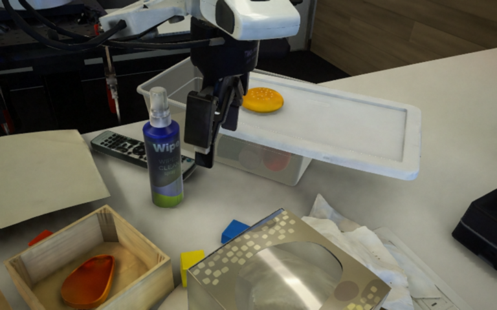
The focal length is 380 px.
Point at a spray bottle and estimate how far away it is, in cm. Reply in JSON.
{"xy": [160, 183], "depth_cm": 56.3}
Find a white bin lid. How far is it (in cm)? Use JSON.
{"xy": [309, 109], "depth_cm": 63.6}
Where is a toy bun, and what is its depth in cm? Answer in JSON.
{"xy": [263, 104], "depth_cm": 60.9}
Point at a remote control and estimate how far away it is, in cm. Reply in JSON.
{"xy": [132, 150], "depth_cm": 68.1}
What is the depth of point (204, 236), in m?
0.55
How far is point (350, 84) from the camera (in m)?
1.00
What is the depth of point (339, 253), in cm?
31.0
